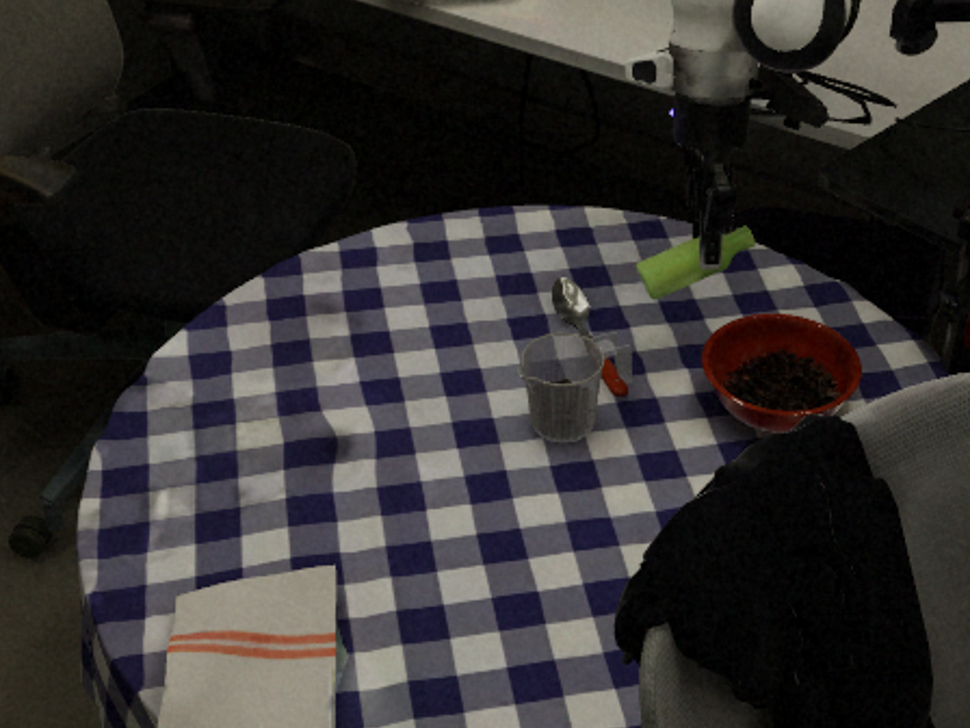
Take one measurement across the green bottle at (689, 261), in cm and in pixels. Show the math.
Real size ~ 12.1 cm
Opposite edges: (643, 282), (753, 234)
Size in pixels = sqrt((753 - 643)**2 + (282 - 234)**2) = 120 px
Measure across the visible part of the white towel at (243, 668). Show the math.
Real size ~ 15.8 cm
Opposite edges: (164, 678), (348, 655)
Size in pixels = sqrt((348 - 164)**2 + (678 - 655)**2) = 185 px
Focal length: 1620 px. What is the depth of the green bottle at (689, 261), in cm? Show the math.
Distance = focal length * real size / size in pixels = 1620 * 12.1 / 120 = 163.3 cm
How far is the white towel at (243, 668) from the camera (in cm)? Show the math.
Distance = focal length * real size / size in pixels = 1620 * 15.8 / 185 = 138.4 cm
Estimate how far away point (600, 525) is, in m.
1.55
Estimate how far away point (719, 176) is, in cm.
156.4
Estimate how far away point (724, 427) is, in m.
1.67
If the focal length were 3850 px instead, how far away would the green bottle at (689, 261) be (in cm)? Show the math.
Distance = focal length * real size / size in pixels = 3850 * 12.1 / 120 = 388.2 cm
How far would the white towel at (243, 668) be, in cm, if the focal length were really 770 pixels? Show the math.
Distance = focal length * real size / size in pixels = 770 * 15.8 / 185 = 65.8 cm
